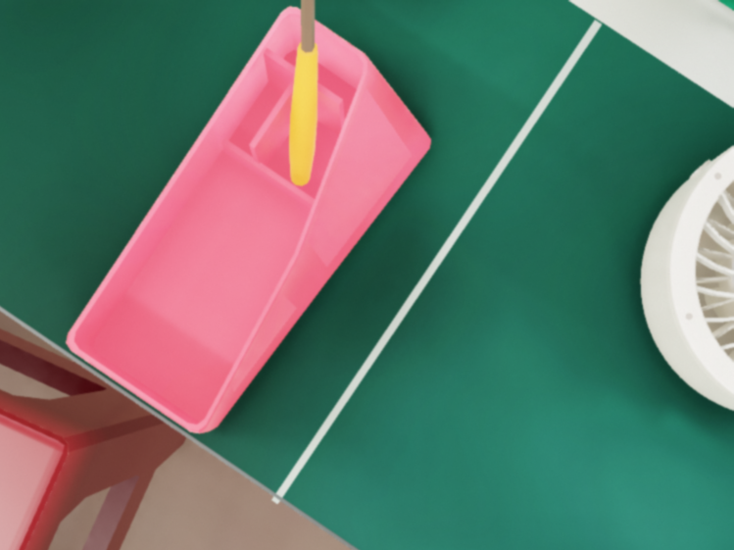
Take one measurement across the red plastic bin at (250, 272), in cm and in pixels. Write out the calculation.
Real size ≈ 20.6 cm
Opposite edges: (140, 397), (369, 59)
Size in the image = √((369 − 140)² + (397 − 59)²) = 408 px
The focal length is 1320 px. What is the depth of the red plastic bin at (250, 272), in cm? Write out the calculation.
Distance from the camera = focal length × real size ÷ size in the image = 1320 × 20.6 ÷ 408 = 66.6 cm
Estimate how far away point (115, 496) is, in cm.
128.3
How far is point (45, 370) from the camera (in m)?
1.289
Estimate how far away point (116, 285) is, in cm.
64.2
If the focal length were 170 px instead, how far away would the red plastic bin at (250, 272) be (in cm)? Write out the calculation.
Distance from the camera = focal length × real size ÷ size in the image = 170 × 20.6 ÷ 408 = 8.6 cm
